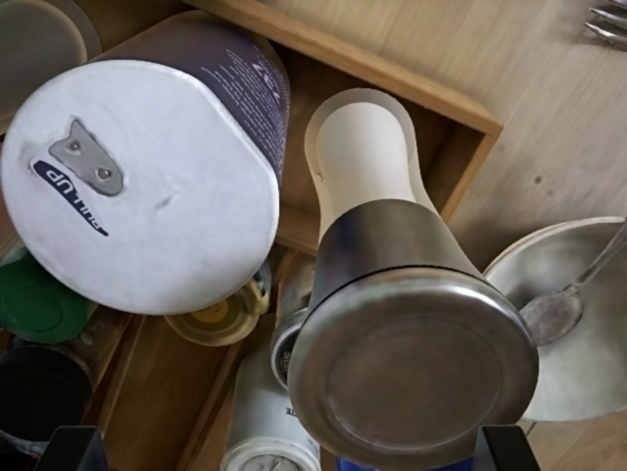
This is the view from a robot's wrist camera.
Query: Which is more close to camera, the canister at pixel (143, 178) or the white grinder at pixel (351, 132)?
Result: the canister
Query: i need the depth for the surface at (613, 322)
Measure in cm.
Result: 35.5 centimetres
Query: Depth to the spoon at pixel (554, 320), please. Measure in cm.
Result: 35.8 centimetres
